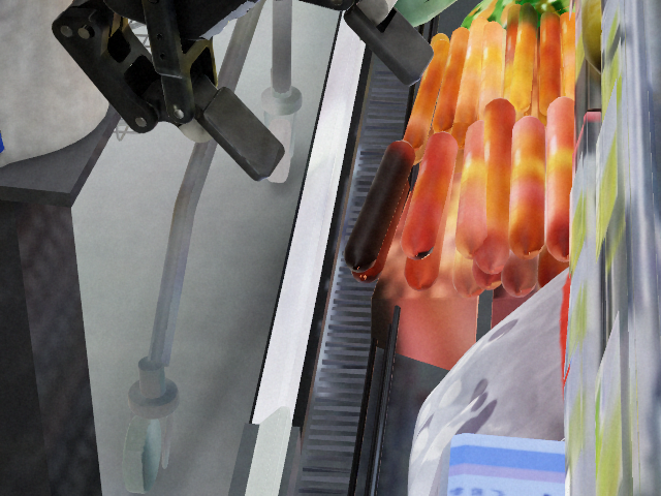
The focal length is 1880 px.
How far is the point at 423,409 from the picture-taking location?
1.404m

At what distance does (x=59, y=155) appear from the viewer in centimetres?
133.2

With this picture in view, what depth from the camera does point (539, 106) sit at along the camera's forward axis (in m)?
1.583

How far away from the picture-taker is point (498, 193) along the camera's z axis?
1455 millimetres

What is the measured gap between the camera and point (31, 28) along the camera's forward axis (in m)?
1.293

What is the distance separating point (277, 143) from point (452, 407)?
590 mm

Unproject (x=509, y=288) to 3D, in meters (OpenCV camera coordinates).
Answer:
(0.133, 0.030, 1.396)

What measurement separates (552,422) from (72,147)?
1.294 feet

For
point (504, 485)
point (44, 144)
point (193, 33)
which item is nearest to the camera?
point (193, 33)

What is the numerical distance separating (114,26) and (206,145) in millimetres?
1204

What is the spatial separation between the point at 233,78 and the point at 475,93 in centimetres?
43.5

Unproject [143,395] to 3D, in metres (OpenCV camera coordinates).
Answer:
(-0.189, 0.148, 1.887)

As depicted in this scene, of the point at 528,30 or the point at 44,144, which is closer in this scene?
the point at 44,144

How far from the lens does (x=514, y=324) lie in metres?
1.328

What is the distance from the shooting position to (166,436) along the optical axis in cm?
188.9

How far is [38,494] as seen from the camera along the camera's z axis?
5.029ft

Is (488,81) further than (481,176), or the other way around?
(488,81)
